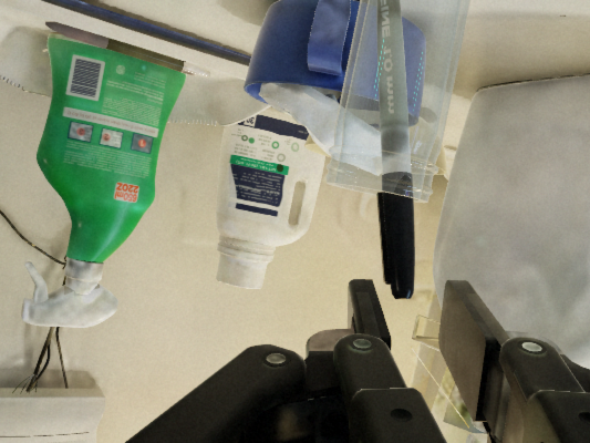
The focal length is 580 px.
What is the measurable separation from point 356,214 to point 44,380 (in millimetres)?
604

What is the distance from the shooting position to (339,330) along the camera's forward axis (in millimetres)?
138

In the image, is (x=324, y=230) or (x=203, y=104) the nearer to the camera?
(x=203, y=104)

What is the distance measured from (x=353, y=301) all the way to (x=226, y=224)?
1.884 ft

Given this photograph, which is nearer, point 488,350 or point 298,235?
point 488,350

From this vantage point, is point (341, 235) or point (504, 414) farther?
point (341, 235)

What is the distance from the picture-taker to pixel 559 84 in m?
0.362

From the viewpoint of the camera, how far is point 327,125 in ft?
1.017

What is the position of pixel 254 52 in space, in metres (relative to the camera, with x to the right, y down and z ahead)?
(-0.024, -0.098, 0.338)

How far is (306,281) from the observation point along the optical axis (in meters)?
1.087

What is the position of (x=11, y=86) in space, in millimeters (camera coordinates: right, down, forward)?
(-387, -184, 809)

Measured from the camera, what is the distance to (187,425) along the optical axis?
0.095 m

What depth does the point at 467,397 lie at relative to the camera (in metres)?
0.141

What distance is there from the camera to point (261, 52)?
326 millimetres

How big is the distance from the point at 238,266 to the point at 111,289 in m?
0.294

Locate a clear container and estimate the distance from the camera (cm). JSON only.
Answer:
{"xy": [402, 40], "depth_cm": 21.9}

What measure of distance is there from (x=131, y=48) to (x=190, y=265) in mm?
522

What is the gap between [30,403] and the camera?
83.9 cm

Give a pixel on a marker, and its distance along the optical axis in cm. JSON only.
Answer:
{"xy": [401, 274], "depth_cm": 21.9}
